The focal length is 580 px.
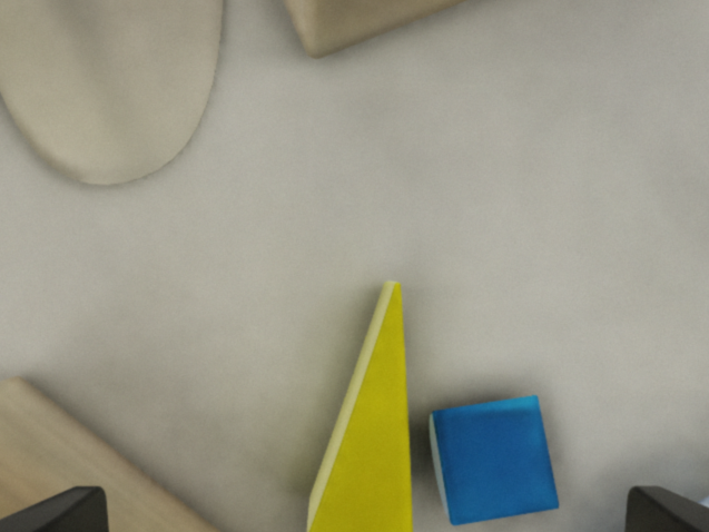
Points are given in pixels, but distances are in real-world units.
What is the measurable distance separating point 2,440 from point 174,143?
8.4cm

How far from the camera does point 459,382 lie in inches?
6.49

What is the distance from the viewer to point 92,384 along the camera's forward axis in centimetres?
16.0

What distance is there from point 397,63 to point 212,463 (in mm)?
124

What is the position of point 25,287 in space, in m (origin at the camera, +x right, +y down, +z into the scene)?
(-0.090, 0.006, 0.160)

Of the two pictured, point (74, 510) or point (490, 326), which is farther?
point (490, 326)

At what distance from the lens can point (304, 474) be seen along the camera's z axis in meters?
0.162

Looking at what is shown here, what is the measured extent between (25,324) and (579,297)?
155 mm

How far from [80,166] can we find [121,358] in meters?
0.053

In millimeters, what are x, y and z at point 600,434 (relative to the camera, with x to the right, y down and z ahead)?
(71, 49, 166)

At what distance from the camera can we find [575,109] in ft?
0.552

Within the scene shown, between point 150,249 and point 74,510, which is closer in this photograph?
point 74,510

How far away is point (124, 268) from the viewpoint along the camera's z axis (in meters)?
0.162

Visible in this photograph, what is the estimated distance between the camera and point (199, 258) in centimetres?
16.3

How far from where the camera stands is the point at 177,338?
0.531ft

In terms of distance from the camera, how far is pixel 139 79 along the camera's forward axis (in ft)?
0.520

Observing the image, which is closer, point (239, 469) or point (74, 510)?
point (74, 510)
